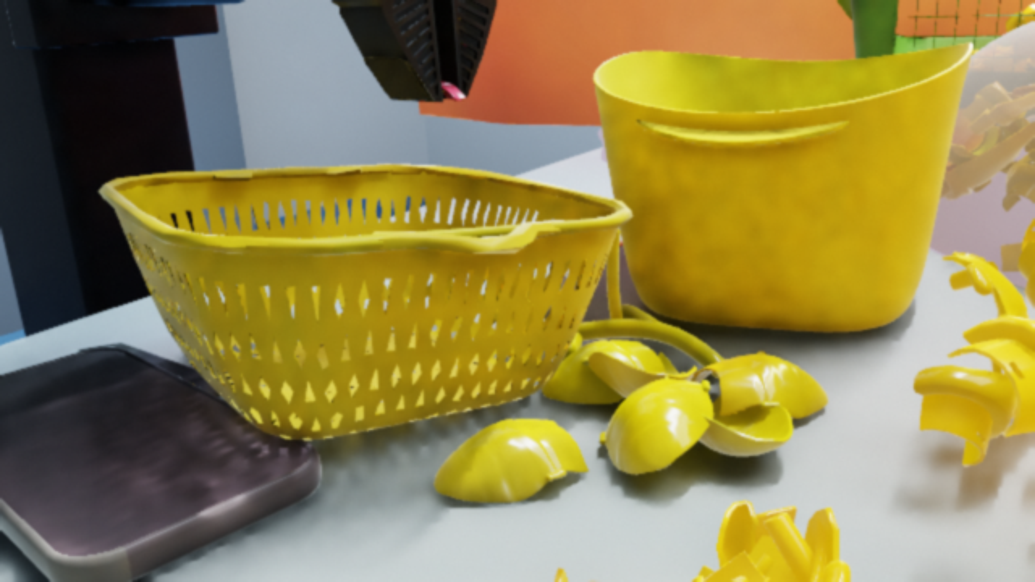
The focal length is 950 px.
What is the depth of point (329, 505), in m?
0.289
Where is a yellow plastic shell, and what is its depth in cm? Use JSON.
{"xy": [738, 380], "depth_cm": 32.0}
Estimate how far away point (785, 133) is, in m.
0.351
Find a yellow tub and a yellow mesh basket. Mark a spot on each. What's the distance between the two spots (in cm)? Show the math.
Yellow tub: at (809, 230), depth ≈ 37.0 cm
Yellow mesh basket: at (343, 265), depth ≈ 26.4 cm
Difference across the image ≈ 16.4 cm
Depth difference = 37.0 - 26.4 = 10.6 cm
Total distance = sqrt(difference across the image^2 + depth difference^2) = sqrt(16.4^2 + 10.6^2) = 19.5 cm
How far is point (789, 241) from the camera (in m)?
0.375
